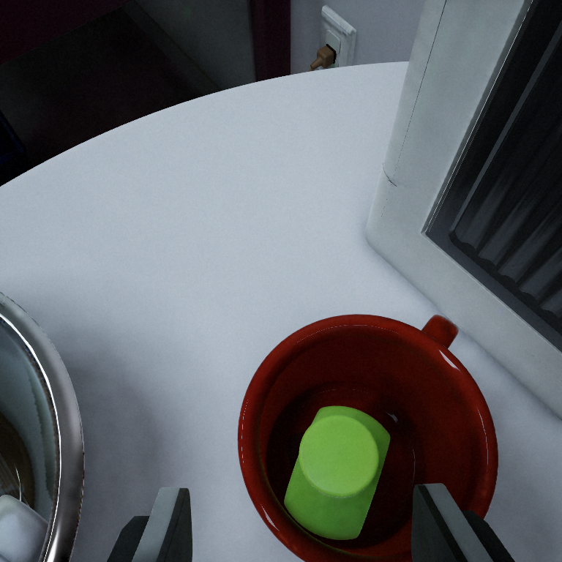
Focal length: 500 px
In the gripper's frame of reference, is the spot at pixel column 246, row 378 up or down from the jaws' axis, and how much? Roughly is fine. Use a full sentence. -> The TCP, moving up or down in the gripper's frame to center on the spot at pixel column 246, row 378, needs to go 2 centimeters down.
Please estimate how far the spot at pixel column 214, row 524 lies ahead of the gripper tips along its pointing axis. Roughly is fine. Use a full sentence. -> In the pointing direction, the distance still to close between the jaws and the spot at pixel column 214, row 524 is 10 centimeters.
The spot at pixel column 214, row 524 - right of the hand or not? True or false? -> False
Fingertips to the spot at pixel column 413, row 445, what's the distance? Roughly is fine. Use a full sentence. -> The spot at pixel column 413, row 445 lies roughly 14 centimeters from the fingertips.
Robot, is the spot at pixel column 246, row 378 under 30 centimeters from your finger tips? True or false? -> True
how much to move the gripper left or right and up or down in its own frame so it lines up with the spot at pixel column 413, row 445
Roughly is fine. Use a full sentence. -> Aligning the claw with the spot at pixel column 413, row 445 in the tool frame takes 6 centimeters right and 4 centimeters down.
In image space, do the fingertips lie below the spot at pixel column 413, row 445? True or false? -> True.
